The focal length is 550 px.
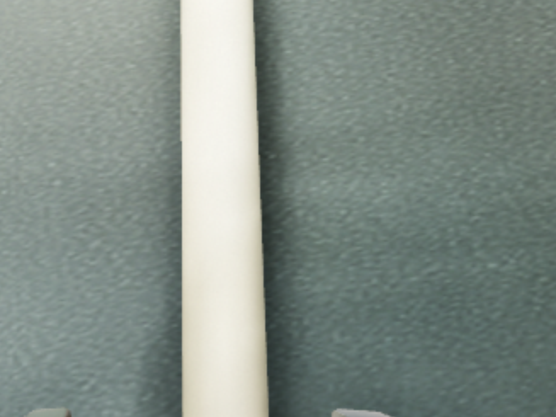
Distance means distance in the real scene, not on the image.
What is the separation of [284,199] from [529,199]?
0.054 metres

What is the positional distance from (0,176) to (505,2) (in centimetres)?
12.5

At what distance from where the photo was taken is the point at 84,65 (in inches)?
4.78

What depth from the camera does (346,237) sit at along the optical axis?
0.125 m

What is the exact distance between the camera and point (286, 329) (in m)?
0.120

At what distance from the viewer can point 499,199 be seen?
0.430 feet

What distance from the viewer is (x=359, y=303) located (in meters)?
0.123

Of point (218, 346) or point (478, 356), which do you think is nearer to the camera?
point (218, 346)

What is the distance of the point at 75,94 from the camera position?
0.394 ft

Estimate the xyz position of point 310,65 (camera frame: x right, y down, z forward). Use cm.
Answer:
(0.7, -3.3, 12.9)

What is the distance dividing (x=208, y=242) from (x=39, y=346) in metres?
0.044

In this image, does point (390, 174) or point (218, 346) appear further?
point (390, 174)

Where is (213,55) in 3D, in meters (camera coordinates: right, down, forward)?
(-0.013, -0.031, 0.108)

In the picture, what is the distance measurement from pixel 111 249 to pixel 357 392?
6.0cm

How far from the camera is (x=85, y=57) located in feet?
0.399

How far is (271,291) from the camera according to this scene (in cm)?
12.0
